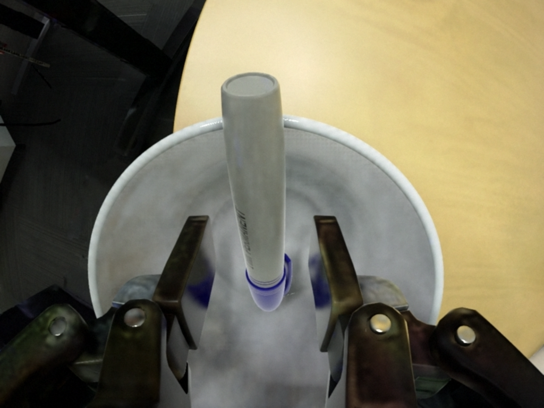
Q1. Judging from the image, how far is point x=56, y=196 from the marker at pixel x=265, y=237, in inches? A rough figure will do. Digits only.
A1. 50

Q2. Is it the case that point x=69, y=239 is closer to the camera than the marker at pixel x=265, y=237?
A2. No

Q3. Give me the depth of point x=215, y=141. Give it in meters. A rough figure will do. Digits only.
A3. 0.09

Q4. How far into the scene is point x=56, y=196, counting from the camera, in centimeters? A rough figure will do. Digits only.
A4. 93

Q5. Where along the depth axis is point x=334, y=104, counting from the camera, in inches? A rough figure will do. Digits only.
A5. 6

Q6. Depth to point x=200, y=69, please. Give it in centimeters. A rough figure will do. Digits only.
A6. 15

